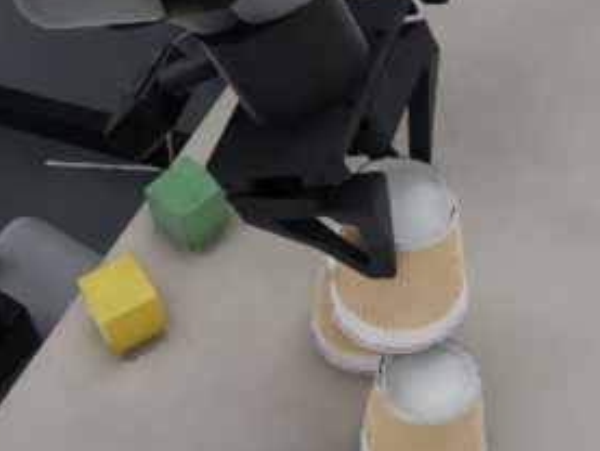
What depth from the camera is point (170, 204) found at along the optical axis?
678mm

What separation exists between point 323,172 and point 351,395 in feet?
0.808

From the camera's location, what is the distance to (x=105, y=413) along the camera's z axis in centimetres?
63.3

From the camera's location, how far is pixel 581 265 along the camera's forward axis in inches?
26.71

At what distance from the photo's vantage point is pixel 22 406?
63.9 cm

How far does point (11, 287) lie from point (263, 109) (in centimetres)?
105.7

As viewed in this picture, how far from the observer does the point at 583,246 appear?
2.254 feet

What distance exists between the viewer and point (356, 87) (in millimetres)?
436

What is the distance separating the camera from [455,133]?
29.45 inches

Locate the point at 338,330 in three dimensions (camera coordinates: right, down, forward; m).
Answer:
(0.022, 0.061, 0.618)

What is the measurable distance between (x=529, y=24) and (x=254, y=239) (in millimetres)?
266

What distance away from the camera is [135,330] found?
64.9cm

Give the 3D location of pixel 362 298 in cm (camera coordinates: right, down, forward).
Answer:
(3.0, 3.6, 52.7)
